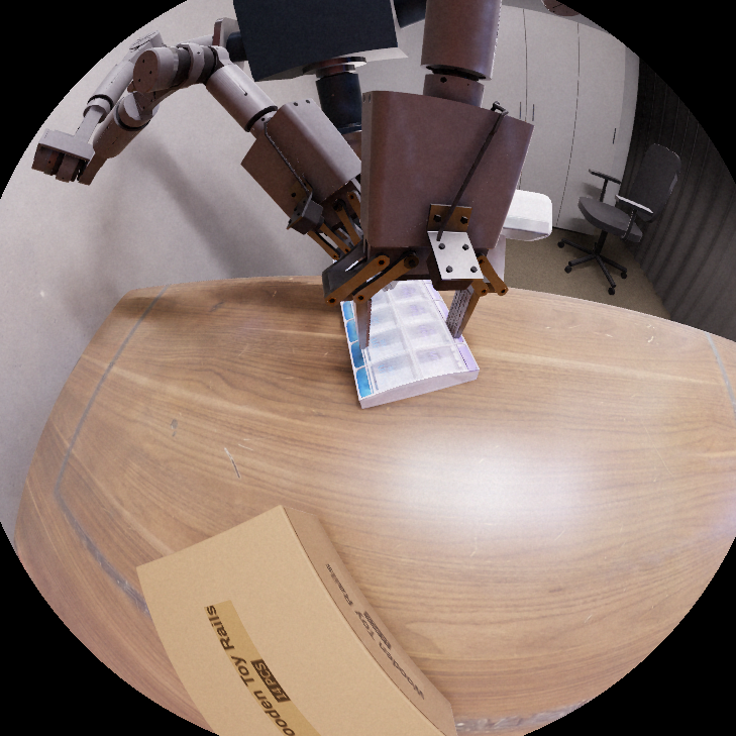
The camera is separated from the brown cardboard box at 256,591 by 115 mm.
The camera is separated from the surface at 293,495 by 214 mm.
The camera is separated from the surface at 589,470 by 179 mm.
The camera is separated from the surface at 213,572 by 122 mm.
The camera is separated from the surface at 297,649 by 93 mm.
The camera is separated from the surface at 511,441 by 212 mm.
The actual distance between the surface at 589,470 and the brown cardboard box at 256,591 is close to 267 mm.
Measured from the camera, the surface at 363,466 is 221 mm away.
